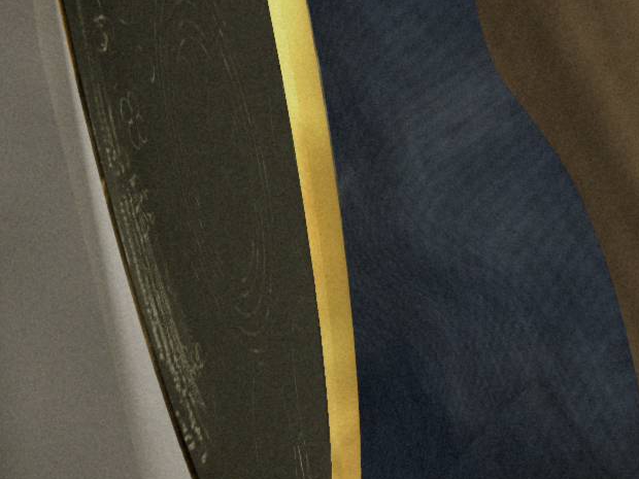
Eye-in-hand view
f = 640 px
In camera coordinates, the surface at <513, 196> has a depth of 12.8 centimetres.
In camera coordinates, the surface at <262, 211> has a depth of 18.6 centimetres.
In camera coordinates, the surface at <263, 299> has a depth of 20.7 centimetres.
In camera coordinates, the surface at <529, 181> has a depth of 12.8 centimetres.
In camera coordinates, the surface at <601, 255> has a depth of 12.3 centimetres.
